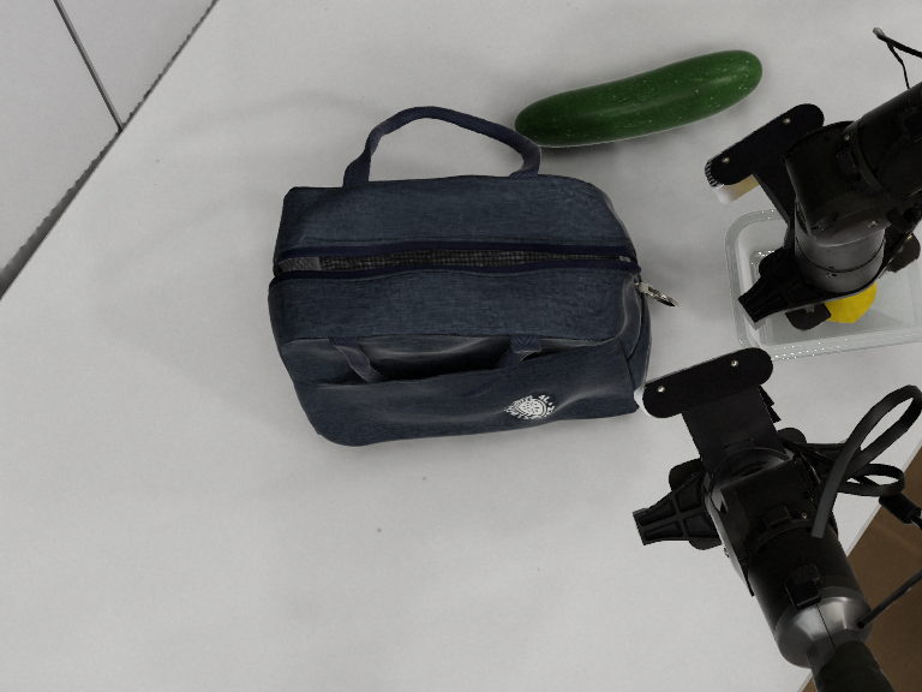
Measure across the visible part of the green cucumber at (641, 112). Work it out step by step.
True size ≈ 4.2 cm
Edges: (632, 74), (647, 134)
Size in pixels = √((647 - 632)² + (134 - 74)²) = 62 px
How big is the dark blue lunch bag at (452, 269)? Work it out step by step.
True size ≈ 23.5 cm
Edges: (267, 290), (635, 249)
Size in pixels = √((635 - 267)² + (290 - 249)²) = 370 px
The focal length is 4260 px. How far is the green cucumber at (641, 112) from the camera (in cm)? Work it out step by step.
Depth = focal length · true size / size in pixels = 4260 · 4.2 / 62 = 288.6 cm
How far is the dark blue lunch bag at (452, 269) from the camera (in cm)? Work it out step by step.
Depth = focal length · true size / size in pixels = 4260 · 23.5 / 370 = 270.6 cm
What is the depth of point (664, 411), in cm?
255.7
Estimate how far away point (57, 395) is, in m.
2.866
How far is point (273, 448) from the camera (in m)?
2.849
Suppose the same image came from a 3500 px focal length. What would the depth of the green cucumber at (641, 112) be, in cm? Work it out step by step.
Depth = focal length · true size / size in pixels = 3500 · 4.2 / 62 = 237.1 cm
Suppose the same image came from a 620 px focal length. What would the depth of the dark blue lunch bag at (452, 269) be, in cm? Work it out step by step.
Depth = focal length · true size / size in pixels = 620 · 23.5 / 370 = 39.4 cm
